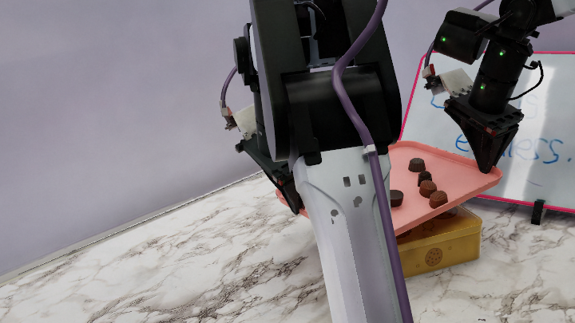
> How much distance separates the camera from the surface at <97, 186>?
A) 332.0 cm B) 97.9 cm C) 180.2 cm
B
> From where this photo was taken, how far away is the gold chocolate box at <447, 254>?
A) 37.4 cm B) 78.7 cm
B
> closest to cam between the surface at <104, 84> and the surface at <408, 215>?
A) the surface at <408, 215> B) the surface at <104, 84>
A
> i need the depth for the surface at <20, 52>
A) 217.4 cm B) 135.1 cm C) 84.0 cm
C
